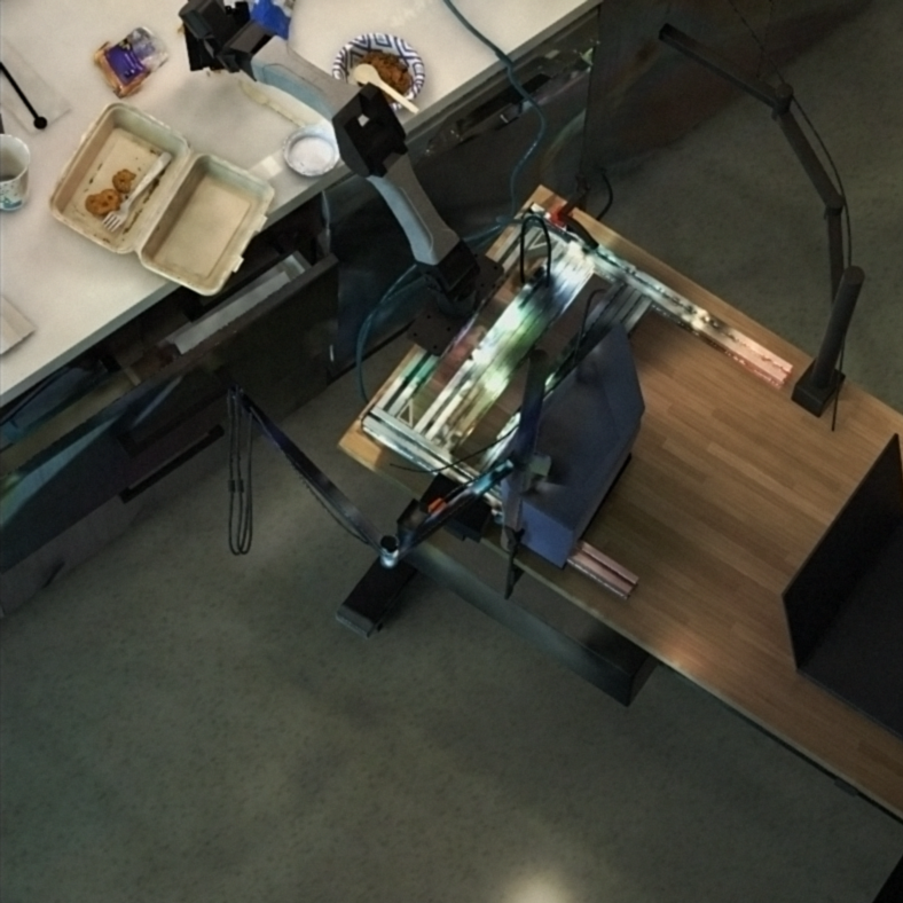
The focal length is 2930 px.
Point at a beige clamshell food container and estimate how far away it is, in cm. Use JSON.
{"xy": [187, 233], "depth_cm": 477.1}
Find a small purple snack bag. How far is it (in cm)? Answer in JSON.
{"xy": [124, 77], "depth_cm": 484.0}
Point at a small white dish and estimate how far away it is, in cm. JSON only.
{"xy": [314, 142], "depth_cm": 486.7}
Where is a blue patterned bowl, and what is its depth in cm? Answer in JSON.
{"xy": [345, 67], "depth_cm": 490.5}
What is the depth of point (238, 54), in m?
4.595
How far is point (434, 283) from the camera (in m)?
4.766
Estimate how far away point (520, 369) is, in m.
4.894
